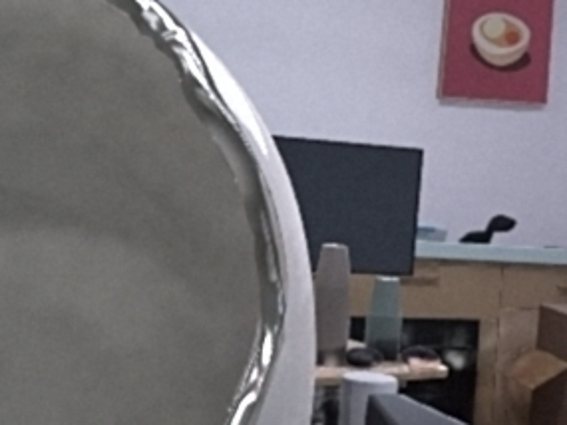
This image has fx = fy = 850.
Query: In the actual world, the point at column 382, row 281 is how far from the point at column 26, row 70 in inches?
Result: About 65.6 inches
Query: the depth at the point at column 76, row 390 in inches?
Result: About 6.7 inches
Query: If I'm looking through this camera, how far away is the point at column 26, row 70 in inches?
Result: About 6.4 inches
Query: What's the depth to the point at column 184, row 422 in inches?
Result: About 6.2 inches
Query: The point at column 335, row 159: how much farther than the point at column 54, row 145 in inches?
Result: About 72.2 inches
